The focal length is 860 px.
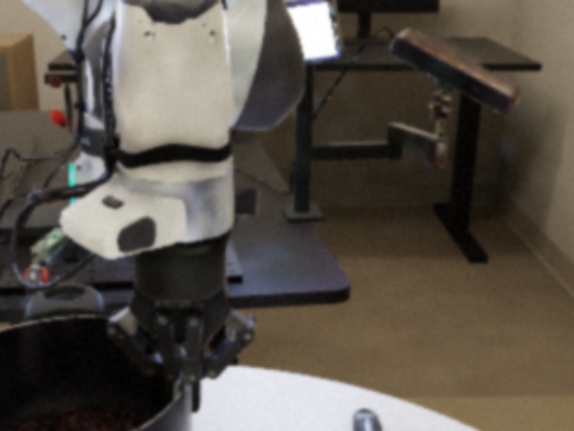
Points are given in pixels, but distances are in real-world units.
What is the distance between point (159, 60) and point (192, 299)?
185 millimetres

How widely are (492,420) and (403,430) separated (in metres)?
1.462

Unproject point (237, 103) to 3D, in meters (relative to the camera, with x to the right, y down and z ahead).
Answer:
(-0.040, -0.090, 0.702)

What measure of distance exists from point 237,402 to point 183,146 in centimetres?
40.6

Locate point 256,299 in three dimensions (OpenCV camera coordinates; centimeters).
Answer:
(-3.9, 10.5, 106.5)

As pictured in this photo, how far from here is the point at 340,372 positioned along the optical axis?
8.111 ft

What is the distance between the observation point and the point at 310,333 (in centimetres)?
270.9

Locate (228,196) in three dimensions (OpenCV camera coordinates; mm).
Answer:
(-45, -14, 649)

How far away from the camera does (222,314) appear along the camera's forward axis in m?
0.689

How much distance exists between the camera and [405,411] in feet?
3.001

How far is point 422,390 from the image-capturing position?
238.2 centimetres

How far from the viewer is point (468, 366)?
8.276ft

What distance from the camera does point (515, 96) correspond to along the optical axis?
1.087m

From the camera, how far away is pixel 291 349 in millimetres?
2598

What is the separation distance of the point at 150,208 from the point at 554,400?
1994 mm

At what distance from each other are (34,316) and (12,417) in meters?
0.103

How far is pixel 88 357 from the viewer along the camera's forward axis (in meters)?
0.862
